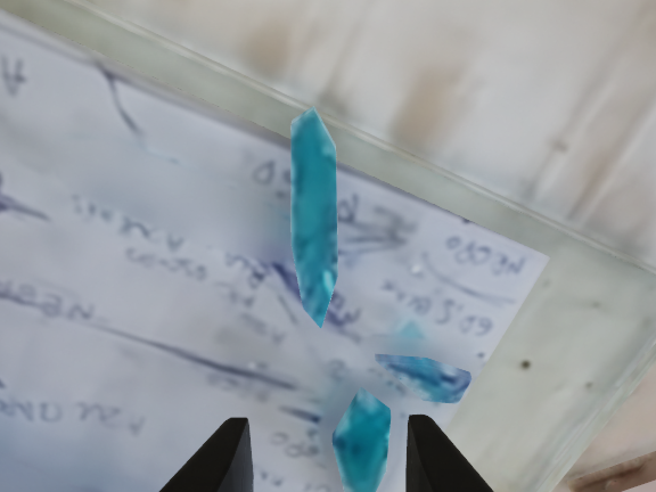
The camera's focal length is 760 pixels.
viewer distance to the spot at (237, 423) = 0.107 m.
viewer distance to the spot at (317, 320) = 0.171 m.
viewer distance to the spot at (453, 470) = 0.088 m.
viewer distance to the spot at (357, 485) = 0.194 m.
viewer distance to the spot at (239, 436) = 0.102 m.
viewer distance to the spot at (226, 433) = 0.103 m.
